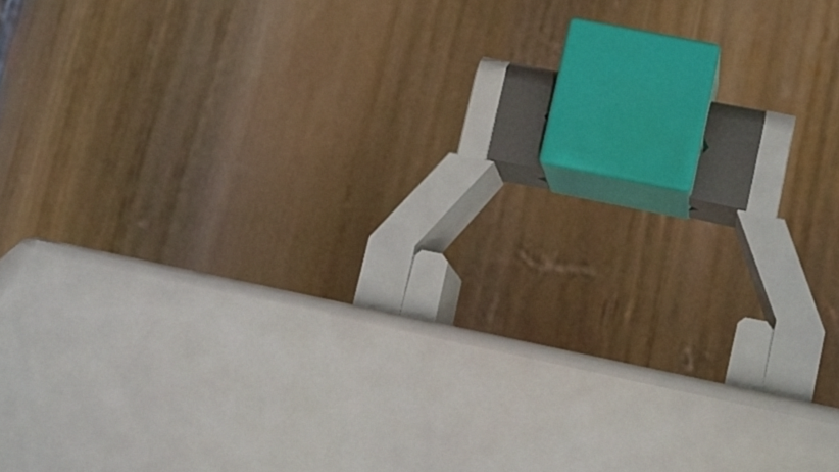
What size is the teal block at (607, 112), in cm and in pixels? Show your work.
Physical span ≈ 2.5 cm
Endpoints: (552, 101), (704, 132)
Apparent span = √((704 − 552)² + (132 − 101)²) = 155 px
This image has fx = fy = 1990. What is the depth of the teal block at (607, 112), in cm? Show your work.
Distance = focal length × physical span ÷ apparent span = 1990 × 2.5 ÷ 155 = 32.1 cm
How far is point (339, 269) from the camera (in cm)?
55.0
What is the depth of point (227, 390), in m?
0.316
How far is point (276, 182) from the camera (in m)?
0.557
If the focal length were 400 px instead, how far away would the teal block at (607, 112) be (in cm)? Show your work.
Distance = focal length × physical span ÷ apparent span = 400 × 2.5 ÷ 155 = 6.5 cm
